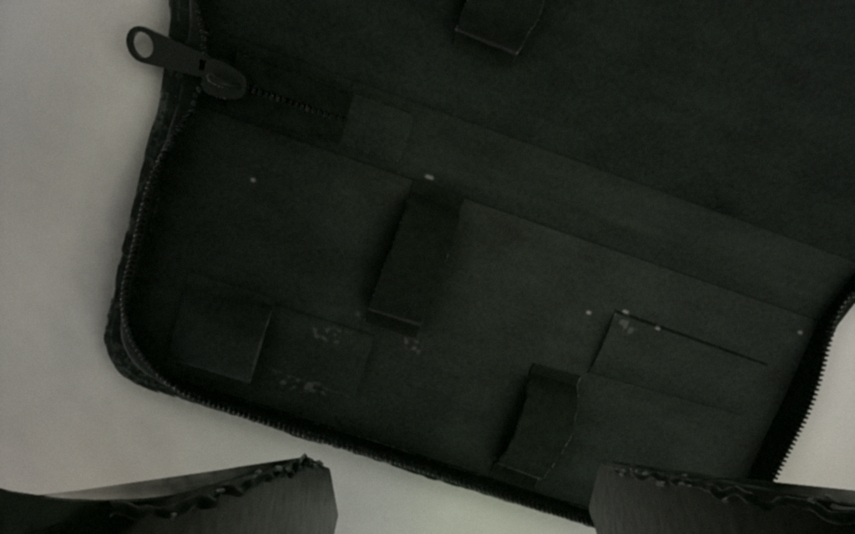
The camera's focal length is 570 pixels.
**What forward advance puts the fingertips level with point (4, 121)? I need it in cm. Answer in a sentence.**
Along where the gripper points, the separation between its tips and point (4, 121) is 9 cm.

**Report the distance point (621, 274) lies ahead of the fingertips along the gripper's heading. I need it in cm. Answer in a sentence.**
Counting only the direction the gripper points, point (621, 274) is ahead of the jaw tips by 9 cm.

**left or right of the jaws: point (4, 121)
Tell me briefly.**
Relative to my fingers, point (4, 121) is on my left.

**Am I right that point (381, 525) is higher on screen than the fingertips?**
No.

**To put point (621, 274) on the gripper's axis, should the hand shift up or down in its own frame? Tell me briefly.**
Shift down.

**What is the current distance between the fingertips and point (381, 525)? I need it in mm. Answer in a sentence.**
The gap between the jaw tips and point (381, 525) is about 121 mm.

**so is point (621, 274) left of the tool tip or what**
no

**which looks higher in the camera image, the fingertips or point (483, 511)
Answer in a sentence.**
In the camera image, the fingertips appear higher than point (483, 511).

